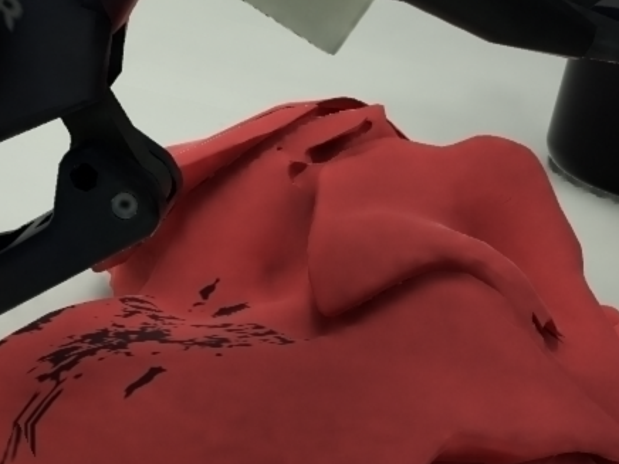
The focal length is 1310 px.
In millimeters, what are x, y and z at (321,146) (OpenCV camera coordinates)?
(4, -27, 416)

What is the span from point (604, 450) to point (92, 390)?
127mm

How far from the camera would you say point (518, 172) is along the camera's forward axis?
391mm

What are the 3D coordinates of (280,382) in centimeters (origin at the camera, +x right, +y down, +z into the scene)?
(-0.7, 3.5, 30.5)

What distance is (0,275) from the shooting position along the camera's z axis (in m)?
0.271

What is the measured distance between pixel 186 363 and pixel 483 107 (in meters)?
0.552

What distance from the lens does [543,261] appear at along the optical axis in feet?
1.262

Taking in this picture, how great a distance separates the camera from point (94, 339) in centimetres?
33.2

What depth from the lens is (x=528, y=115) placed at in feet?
2.745

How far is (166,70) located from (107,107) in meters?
0.509

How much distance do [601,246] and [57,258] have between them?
1.313 ft

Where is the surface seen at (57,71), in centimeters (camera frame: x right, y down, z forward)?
(-5.0, -3.2, 25.9)

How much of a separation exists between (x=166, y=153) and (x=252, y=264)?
110 millimetres

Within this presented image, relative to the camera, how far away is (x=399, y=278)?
1.113 feet

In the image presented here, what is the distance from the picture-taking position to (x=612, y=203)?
69.2 centimetres

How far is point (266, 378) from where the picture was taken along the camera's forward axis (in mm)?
307

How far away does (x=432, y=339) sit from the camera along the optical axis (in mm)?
324

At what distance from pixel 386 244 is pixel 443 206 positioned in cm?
4.2
